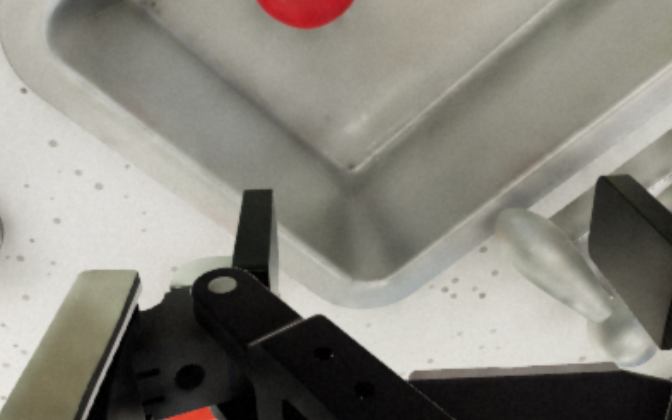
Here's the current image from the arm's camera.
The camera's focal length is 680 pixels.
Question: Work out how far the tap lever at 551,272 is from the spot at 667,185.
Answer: The real-world distance between the tap lever at 551,272 and the spot at 667,185 is approximately 5 cm.

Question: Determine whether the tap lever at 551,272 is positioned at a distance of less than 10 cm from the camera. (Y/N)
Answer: N

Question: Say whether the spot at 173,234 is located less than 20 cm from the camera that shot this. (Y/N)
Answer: N

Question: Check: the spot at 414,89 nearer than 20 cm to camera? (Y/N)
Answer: N

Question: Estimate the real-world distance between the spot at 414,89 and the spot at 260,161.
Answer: The straight-line distance between the spot at 414,89 and the spot at 260,161 is 8 cm.

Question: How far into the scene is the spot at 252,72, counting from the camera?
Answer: By my estimate, the spot at 252,72 is 29 cm from the camera.

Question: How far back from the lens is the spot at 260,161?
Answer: The spot at 260,161 has a depth from the camera of 28 cm.

